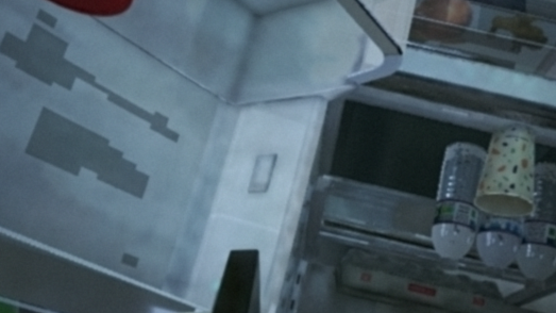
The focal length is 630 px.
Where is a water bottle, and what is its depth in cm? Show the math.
Pixel: (453, 235)
Endpoints: (449, 258), (466, 142)
Apparent size = √((466 - 449)² + (258 - 142)²) = 117 px
Actual size ≈ 18.1 cm
Distance from the camera = focal length × actual size / apparent size = 630 × 18.1 / 117 = 97.5 cm
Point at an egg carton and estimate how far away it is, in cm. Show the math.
Pixel: (439, 287)
Endpoints: (334, 268), (502, 307)
Apparent size = √((502 - 334)² + (307 - 268)²) = 172 px
Actual size ≈ 28.3 cm
Distance from the camera = focal length × actual size / apparent size = 630 × 28.3 / 172 = 103.7 cm
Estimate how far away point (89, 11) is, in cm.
32.8
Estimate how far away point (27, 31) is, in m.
0.425
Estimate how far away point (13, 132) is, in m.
0.415
